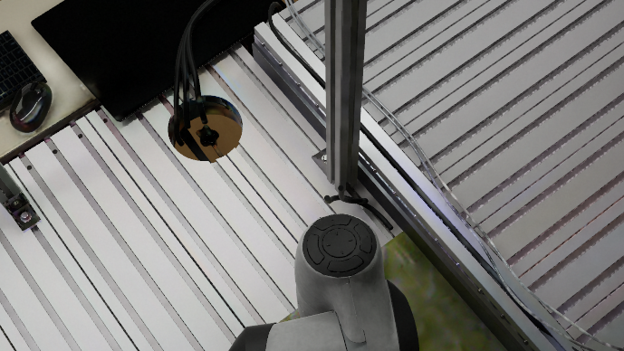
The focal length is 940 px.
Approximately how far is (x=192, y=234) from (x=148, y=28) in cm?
31.5

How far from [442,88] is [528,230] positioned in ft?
0.72

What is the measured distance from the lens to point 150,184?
1244 millimetres

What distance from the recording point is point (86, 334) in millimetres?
1156

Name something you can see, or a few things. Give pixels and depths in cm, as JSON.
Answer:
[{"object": "mouse", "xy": [28, 97], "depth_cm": 127.1}]

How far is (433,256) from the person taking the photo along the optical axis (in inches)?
45.97

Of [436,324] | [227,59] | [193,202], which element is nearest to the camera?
[436,324]

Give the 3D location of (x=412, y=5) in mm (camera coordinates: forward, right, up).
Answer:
(1286, 138, 233)

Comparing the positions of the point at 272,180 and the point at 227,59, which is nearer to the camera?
the point at 272,180

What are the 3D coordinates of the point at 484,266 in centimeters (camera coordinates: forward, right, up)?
(111.0, 20.4, -10.8)

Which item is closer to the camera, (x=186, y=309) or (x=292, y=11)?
(x=186, y=309)

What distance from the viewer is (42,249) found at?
1206mm

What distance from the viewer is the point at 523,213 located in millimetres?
1150

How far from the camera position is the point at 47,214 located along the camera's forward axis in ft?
4.03

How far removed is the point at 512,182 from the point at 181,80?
0.47 metres

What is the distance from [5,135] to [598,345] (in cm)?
81.3

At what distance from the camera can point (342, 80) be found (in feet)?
3.20

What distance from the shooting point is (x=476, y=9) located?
1.27 m
